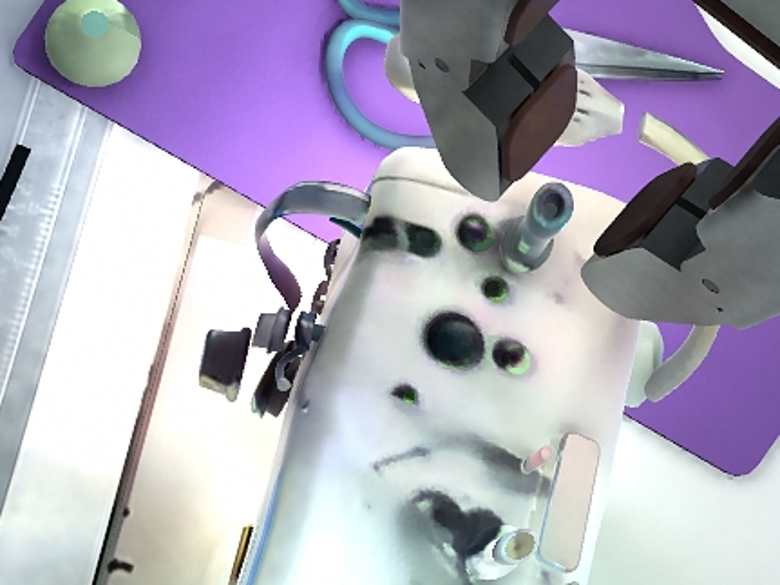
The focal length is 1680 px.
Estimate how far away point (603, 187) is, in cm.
75.5
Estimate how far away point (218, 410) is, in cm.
70.2
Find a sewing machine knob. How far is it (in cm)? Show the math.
Position in the image: (219, 379)
Edge pixels: (217, 392), (229, 331)
Size in pixels = √((229 - 217)² + (392 - 331)²) = 62 px
Physical size ≈ 2.2 cm
Depth = focal length · physical size / size in pixels = 1680 · 2.2 / 62 = 59.6 cm
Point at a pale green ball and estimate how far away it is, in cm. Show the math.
Position in the image: (84, 46)
Edge pixels: (45, 40), (141, 40)
Size in pixels = 141 - 45 = 96 px
Physical size ≈ 4.1 cm
Depth = focal length · physical size / size in pixels = 1680 · 4.1 / 96 = 71.7 cm
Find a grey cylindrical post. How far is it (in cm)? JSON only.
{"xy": [520, 252], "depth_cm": 50.2}
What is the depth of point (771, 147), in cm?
37.0
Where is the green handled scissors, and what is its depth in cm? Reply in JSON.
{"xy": [370, 19], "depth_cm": 75.2}
